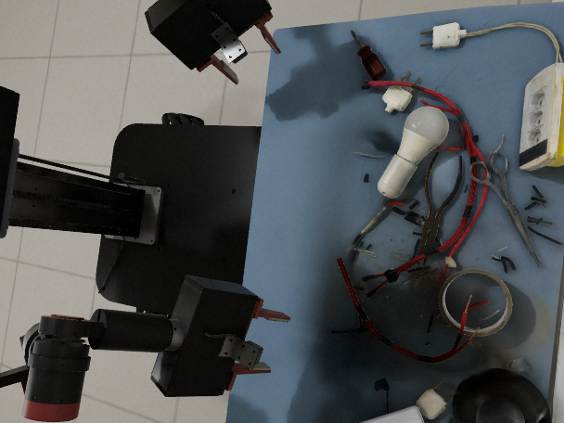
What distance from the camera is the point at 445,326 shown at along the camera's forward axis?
69.6 cm

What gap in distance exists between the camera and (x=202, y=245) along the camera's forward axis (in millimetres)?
1382

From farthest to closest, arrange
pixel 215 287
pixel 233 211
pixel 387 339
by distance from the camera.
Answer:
pixel 233 211 → pixel 387 339 → pixel 215 287

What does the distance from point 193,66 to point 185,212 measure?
29.90 inches

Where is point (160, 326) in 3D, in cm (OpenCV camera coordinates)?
(-13.8, 13.0, 55.1)

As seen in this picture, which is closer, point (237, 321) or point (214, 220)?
point (237, 321)

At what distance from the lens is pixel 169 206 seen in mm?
1436

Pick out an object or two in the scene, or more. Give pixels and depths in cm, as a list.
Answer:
- white light bulb [418,136]: 68.7 cm
- metal scissors [519,224]: 67.5 cm
- triple outlet [556,134]: 60.3 cm
- red wire [413,355]: 68.1 cm

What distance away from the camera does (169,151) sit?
1.46 metres

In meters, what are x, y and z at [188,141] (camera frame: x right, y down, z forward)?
(-0.274, -0.203, 1.434)

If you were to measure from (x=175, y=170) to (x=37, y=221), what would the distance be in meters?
0.45

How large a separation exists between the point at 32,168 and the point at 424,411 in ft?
2.97

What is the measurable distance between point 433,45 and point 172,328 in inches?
21.05

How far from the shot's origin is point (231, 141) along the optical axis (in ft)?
4.54

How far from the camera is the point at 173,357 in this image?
57.9 cm

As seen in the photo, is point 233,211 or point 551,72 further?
point 233,211

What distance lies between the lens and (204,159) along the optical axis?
4.621 feet

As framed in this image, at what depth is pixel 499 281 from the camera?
0.64 metres
